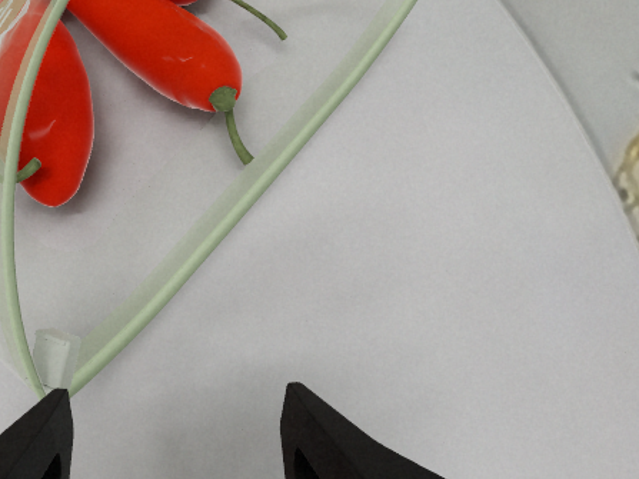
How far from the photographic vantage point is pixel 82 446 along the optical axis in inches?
6.38

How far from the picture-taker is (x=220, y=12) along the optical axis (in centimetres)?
23.5

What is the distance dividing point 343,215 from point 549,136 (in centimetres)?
14.2

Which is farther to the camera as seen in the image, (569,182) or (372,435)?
(569,182)

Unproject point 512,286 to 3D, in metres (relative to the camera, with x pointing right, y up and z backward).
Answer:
(0.093, -0.022, -0.234)

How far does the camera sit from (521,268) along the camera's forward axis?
0.239 metres

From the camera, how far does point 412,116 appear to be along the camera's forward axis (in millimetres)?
246

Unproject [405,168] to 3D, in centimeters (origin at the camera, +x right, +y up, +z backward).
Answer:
(4.0, 3.2, -23.5)

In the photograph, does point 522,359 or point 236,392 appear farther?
point 522,359

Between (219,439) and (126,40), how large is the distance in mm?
156

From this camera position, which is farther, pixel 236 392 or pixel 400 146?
pixel 400 146

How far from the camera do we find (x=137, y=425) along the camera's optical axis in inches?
6.72

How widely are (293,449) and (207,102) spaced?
133 mm

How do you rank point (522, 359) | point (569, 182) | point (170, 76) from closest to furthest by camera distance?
point (170, 76), point (522, 359), point (569, 182)

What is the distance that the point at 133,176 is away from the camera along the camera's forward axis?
0.198 m

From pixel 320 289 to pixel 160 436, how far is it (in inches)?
3.33

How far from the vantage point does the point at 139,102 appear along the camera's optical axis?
0.208 metres

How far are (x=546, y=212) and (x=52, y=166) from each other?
9.16 inches

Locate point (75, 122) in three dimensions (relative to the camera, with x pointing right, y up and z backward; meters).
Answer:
(-0.082, 0.041, -0.158)

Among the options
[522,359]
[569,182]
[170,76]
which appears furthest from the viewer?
[569,182]

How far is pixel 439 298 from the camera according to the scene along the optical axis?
22.1 centimetres

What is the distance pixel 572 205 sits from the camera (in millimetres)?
262
